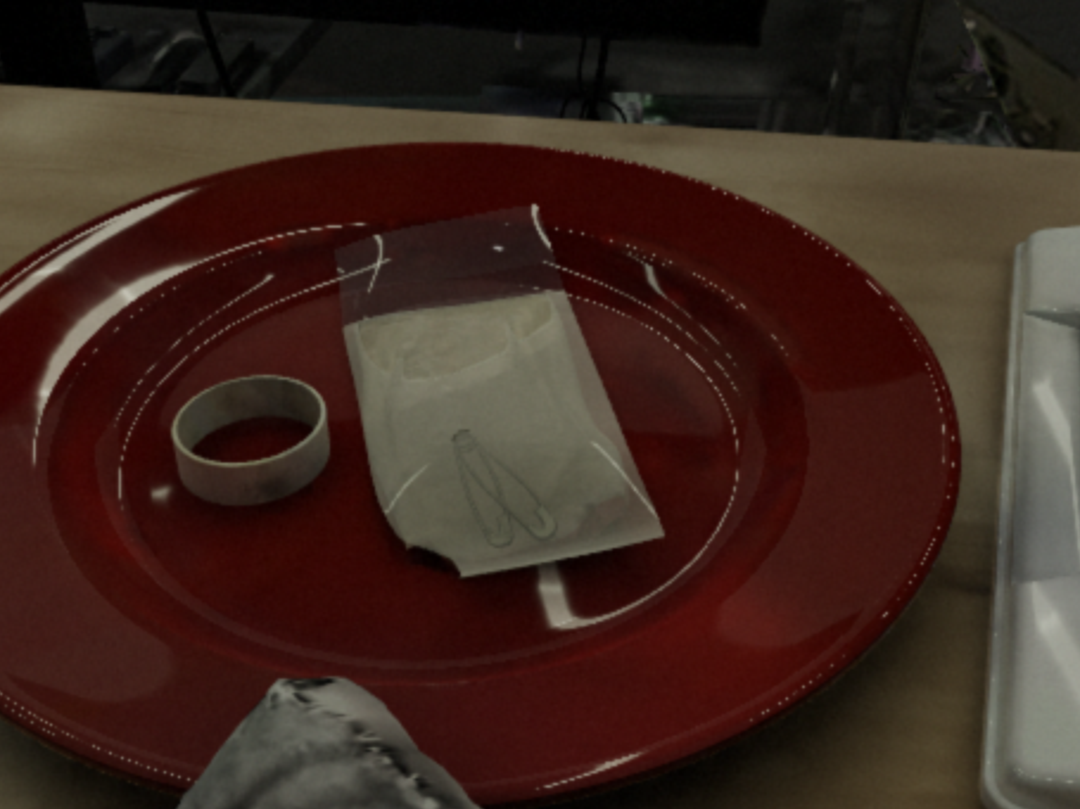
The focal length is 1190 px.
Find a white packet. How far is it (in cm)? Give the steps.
Position in the image: (435, 368)
Endpoints: (363, 424), (595, 366)
Span in pixels = sqrt((595 - 363)^2 + (424 - 366)^2) = 239 px
Actual span: about 6.2 cm
Distance from the camera = focal length * actual span / span in pixels = 1190 * 6.2 / 239 = 30.9 cm
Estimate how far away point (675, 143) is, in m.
0.474
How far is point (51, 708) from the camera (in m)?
0.210
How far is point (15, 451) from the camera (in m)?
0.279
